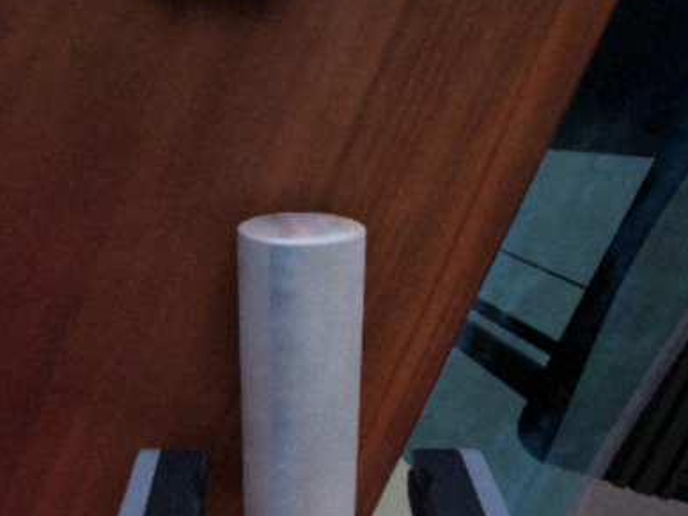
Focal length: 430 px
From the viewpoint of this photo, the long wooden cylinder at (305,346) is 94 millimetres away.
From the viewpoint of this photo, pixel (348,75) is 109 millimetres away.
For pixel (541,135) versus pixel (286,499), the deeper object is pixel (541,135).
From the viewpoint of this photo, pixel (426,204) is 132 millimetres away.
